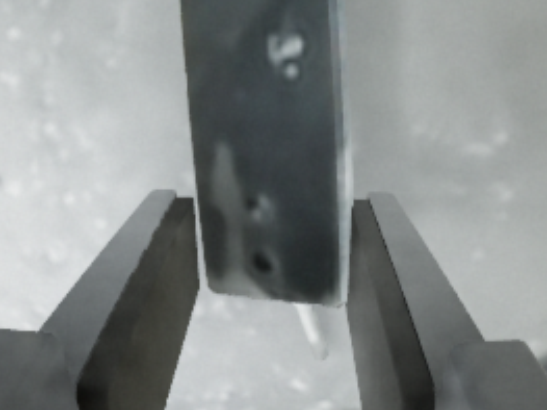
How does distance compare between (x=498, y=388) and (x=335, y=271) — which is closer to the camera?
(x=498, y=388)

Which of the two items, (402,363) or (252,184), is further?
(252,184)

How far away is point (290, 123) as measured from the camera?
7.7cm

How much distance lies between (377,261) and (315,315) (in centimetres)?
5.5

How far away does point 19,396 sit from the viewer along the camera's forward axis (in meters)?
0.03

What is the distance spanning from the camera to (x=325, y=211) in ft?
0.26

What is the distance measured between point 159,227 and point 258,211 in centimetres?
1.8

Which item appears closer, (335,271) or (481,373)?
(481,373)

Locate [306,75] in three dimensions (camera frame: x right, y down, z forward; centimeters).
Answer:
(0.5, -1.8, 7.3)

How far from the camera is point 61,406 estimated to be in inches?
1.53

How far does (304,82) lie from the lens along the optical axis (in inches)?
2.91

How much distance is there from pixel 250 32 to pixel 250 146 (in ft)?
0.06

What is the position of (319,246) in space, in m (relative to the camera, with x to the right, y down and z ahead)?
(0.007, 0.006, 0.082)

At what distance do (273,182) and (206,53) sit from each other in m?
0.02

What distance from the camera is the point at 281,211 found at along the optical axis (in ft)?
0.27

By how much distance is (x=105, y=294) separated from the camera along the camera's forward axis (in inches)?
2.21

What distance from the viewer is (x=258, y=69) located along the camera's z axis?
76mm

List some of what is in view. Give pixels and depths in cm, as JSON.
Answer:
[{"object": "dark flat metal bar", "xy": [258, 125], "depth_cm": 7.9}]
